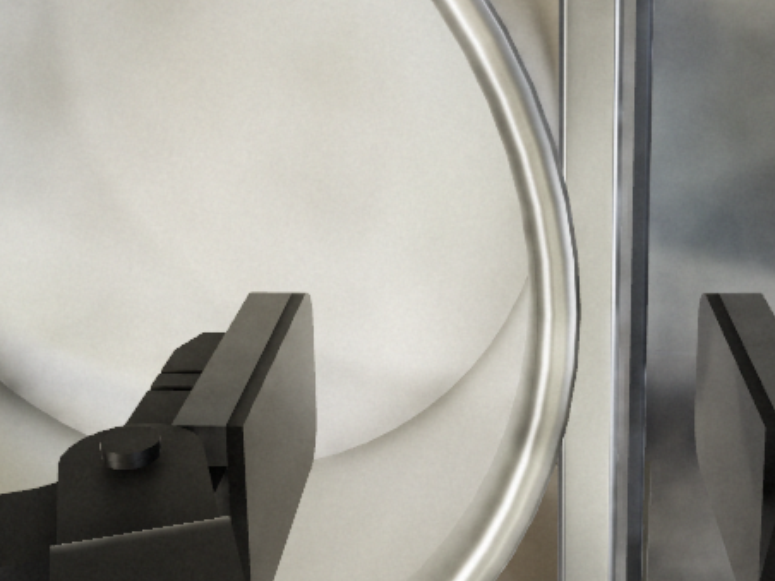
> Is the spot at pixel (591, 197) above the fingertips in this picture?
Yes.
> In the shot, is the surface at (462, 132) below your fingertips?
No.
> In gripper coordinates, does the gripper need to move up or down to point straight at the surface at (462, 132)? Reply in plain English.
To aim directly at the surface at (462, 132), the end effector must shift, in its own frame, up.
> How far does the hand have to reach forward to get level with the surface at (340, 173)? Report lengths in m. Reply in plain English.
Projected onto the approach axis, the distance from the fingertips to the surface at (340, 173) comes to 0.03 metres.
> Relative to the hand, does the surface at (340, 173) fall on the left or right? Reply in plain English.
To line up with the surface at (340, 173), the gripper must shift left.
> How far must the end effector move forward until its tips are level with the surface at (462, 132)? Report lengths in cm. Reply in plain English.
The surface at (462, 132) lies ahead of the gripper tips, along the gripper axis, by 3 centimetres.
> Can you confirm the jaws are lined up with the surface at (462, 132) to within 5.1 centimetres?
Yes
